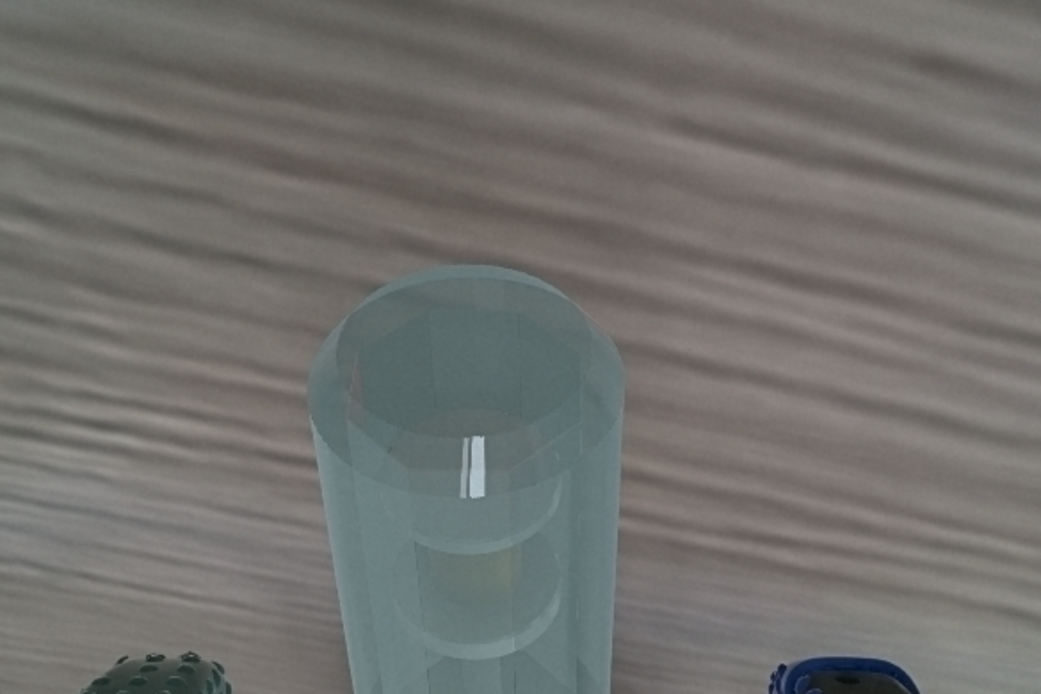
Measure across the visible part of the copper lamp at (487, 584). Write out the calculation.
True size: about 2.6 cm
Endpoints: (336, 584), (615, 584)
Apparent size = 615 - 336 = 279 px
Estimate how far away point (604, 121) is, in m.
0.129
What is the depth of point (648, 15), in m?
0.121
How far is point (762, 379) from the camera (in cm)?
14.9
